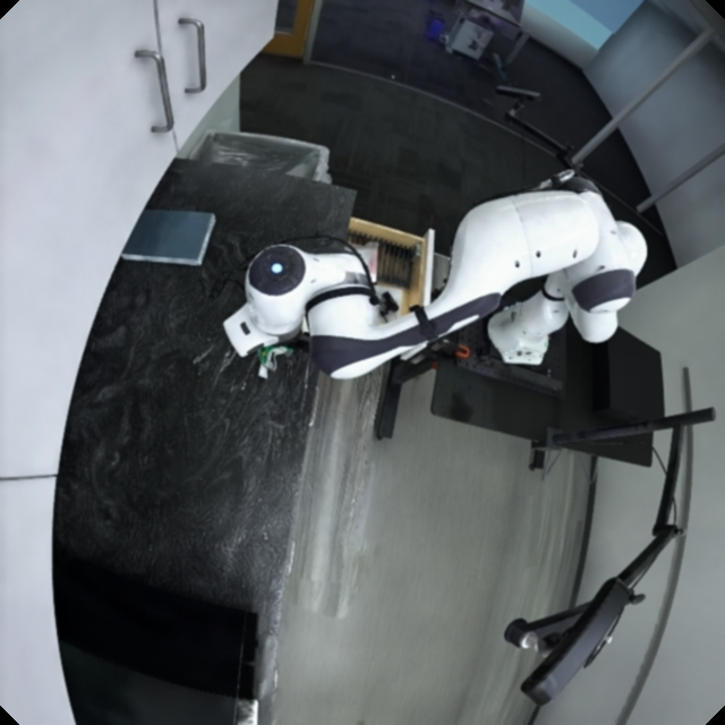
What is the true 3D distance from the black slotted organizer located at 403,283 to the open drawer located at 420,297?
0.10 m
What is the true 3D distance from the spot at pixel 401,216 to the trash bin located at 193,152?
1.39 m
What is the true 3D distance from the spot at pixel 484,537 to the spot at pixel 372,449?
0.85 m
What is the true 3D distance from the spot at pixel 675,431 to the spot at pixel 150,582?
1.27 m
